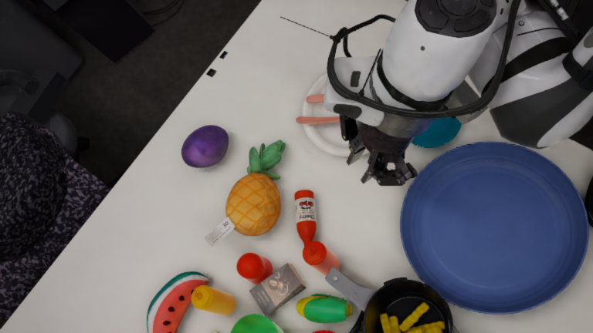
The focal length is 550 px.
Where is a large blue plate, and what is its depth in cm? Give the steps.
Position in the image: (466, 244)
Edge pixels: (494, 141), (494, 314)
Apparent size = 314 - 141 = 173 px
True size ≈ 24.9 cm
Distance from the camera = focal length · true size / apparent size = 550 · 24.9 / 173 = 79.2 cm
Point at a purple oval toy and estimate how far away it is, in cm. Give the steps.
Position in the image: (209, 144)
Edge pixels: (182, 146), (227, 146)
Apparent size = 227 - 182 = 45 px
True size ≈ 7.8 cm
Distance from the camera = focal length · true size / apparent size = 550 · 7.8 / 45 = 95.3 cm
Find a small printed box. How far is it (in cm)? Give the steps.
Position in the image: (268, 289)
Edge pixels: (258, 303), (298, 274)
Apparent size = √((298 - 258)² + (303 - 274)²) = 49 px
True size ≈ 7.7 cm
Distance from the camera = focal length · true size / apparent size = 550 · 7.7 / 49 = 86.4 cm
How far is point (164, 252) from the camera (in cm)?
95.1
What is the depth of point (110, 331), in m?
0.927
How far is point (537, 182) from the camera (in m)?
0.801
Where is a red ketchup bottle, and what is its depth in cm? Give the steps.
Position in the image: (319, 262)
Edge pixels: (312, 267), (328, 249)
Apparent size = √((328 - 312)² + (267 - 249)²) = 24 px
True size ≈ 3.4 cm
Distance from the camera = focal length · true size / apparent size = 550 · 3.4 / 24 = 77.9 cm
